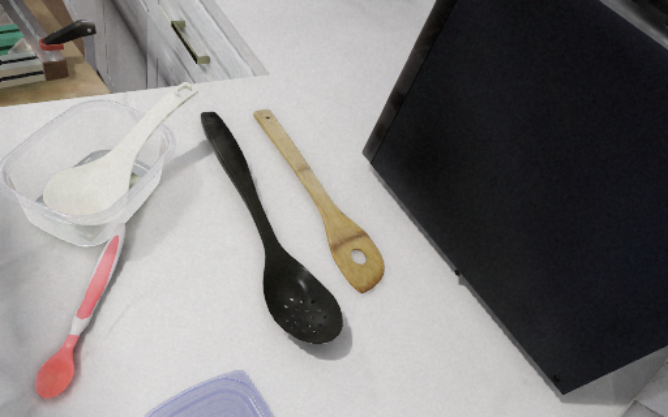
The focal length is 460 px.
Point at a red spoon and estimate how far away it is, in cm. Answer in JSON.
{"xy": [64, 369], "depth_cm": 37.6}
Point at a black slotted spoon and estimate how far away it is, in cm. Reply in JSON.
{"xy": [285, 283], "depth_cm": 49.2}
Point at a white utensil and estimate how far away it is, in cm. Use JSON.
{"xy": [116, 168], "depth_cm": 47.3}
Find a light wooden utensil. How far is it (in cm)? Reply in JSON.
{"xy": [337, 233], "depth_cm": 54.9}
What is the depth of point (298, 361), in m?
0.446
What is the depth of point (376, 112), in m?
0.742
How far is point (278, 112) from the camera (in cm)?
66.8
